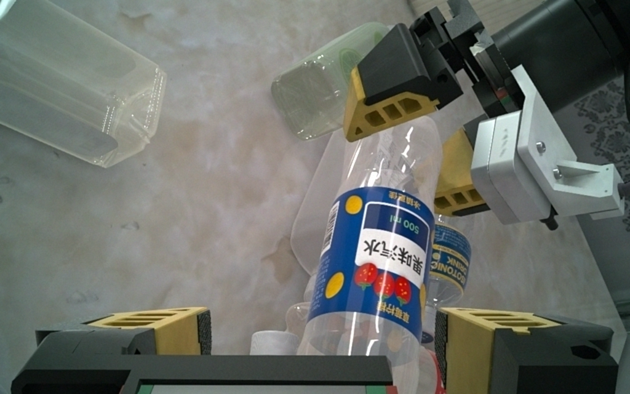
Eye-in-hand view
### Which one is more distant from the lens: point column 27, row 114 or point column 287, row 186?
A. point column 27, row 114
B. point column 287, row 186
B

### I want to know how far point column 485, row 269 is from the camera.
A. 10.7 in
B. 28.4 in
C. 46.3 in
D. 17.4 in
B

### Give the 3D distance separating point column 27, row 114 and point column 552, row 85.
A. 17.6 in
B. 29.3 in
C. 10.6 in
C

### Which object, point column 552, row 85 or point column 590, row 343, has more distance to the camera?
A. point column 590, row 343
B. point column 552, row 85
B

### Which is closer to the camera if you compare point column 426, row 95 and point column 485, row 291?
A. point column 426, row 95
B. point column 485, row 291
A

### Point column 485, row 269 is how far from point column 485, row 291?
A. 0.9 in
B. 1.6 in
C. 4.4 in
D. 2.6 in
A

